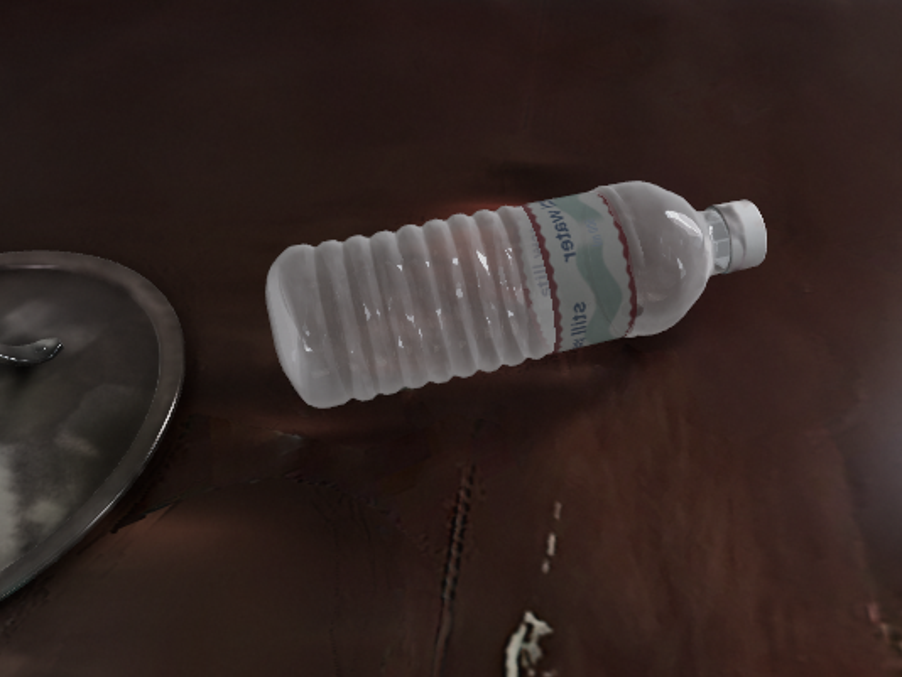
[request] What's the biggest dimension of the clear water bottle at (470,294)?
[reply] 179 millimetres
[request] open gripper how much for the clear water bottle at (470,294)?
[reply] 61 millimetres
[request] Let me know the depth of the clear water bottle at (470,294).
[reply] 266 millimetres
